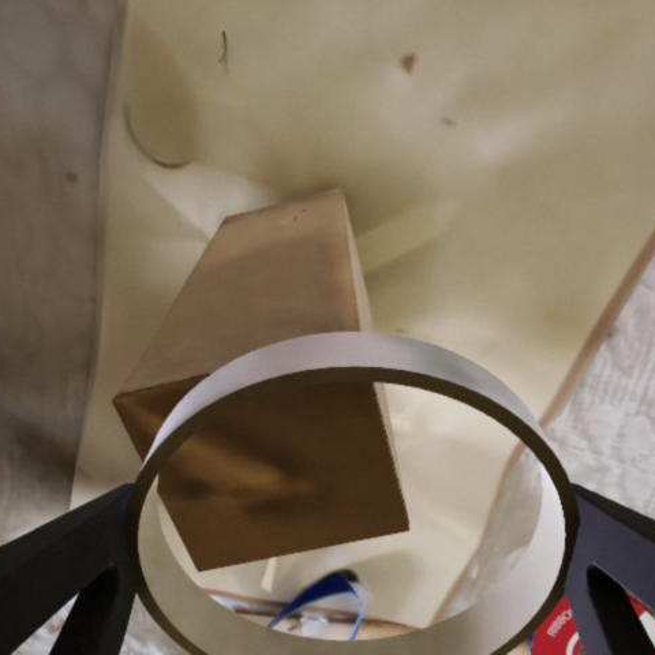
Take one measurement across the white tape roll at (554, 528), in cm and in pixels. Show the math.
Actual span ≈ 7.4 cm
Edge pixels: (131, 493), (574, 493)
Span in pixels = 574 − 131 = 443 px
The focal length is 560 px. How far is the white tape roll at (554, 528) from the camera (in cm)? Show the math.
Depth = focal length × actual span ÷ span in pixels = 560 × 7.4 ÷ 443 = 9.4 cm
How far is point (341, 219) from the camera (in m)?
0.230
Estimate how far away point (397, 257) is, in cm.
30.2
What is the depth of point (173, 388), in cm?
13.4
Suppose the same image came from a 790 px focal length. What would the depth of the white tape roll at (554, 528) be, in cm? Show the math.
Depth = focal length × actual span ÷ span in pixels = 790 × 7.4 ÷ 443 = 13.2 cm
